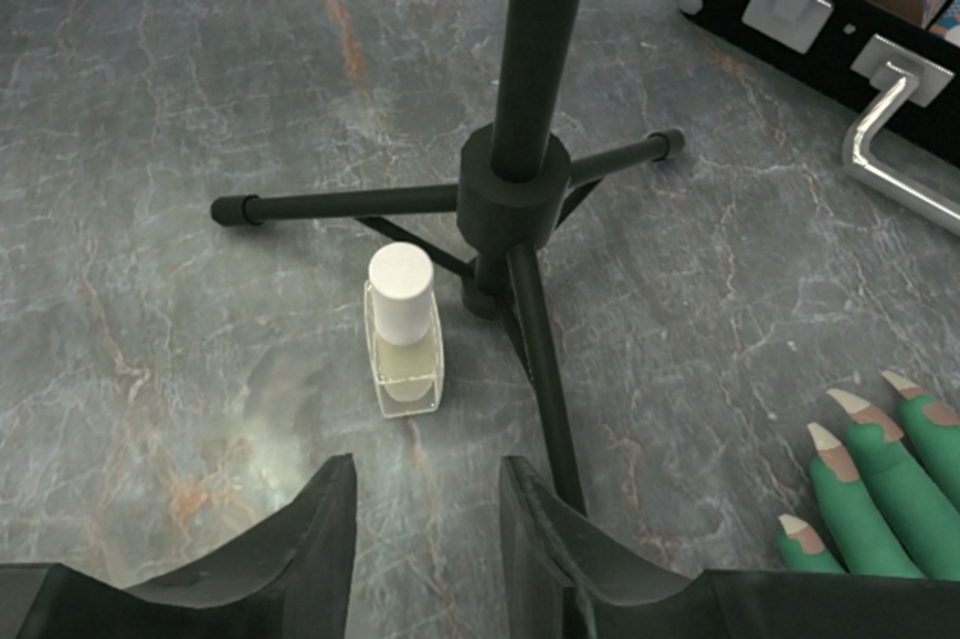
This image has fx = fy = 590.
<question>L/R offset to the nail polish bottle from the tips (cm)?</question>
<answer>Left 0.5 cm</answer>
<question>How far is the black tripod stand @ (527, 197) from the end effector fingertips (cm)?</question>
<answer>~6.2 cm</answer>
<question>Looking down the gripper's axis, how far ahead of the tips is the white nail polish cap @ (402, 266) (cm)?</question>
<answer>~3.2 cm</answer>
<question>how far do the fingers have to go forward to get to the nail polish bottle
In cm, please.</question>
<answer>~3.1 cm</answer>
<question>Say the depth of pixel (80, 58). In cm, please.</question>
<answer>~25.2 cm</answer>
<question>Is pixel (907, 232) to your left, gripper-wise?</question>
<answer>No</answer>
